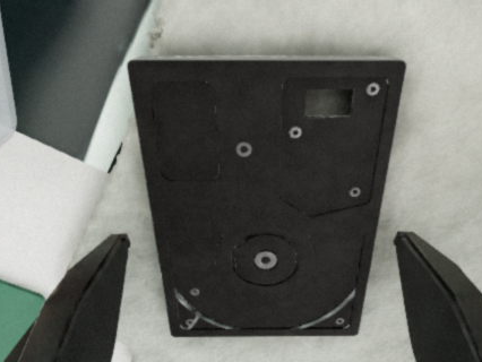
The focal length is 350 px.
Is it a move to the right to line the TCP up with the point at (205, 88)? -> no
Which way, and how far, should the hand shift sideways to be centered on the point at (175, 163)? Reply in plain English. -> About 26 millimeters to the left.
How far does the arm still need to advance before the fingertips are even with the point at (396, 3)? Reply in plain English. -> 26 millimeters from the fingertips.
Where does the point at (396, 3) sit, left or right, with respect to the gripper? Reply in plain English. -> Right for the point at (396, 3).
How far away from the viewer does the point at (175, 163) sit? Reply in plain English. -> Somewhere near 100 millimeters.
Determine if the end effector, advanced 30 millimeters along its pointing direction, would still be short of the point at (205, 88). -> no
